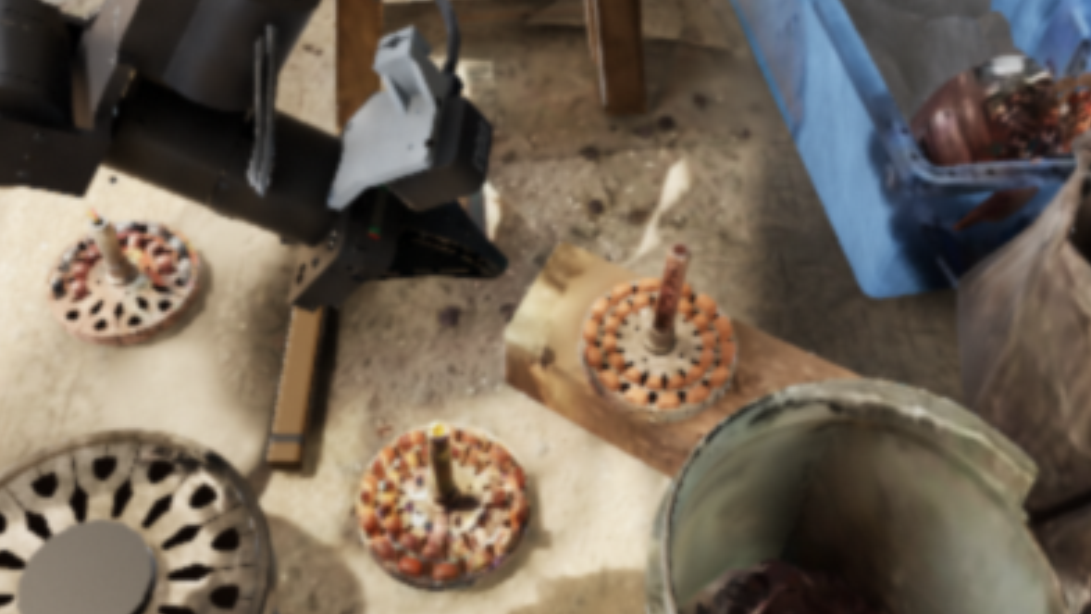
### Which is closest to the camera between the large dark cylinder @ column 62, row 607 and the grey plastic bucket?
The large dark cylinder.

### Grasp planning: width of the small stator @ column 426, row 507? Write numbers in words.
Thirteen centimetres.

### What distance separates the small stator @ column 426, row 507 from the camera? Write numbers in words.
Seventy-nine centimetres.

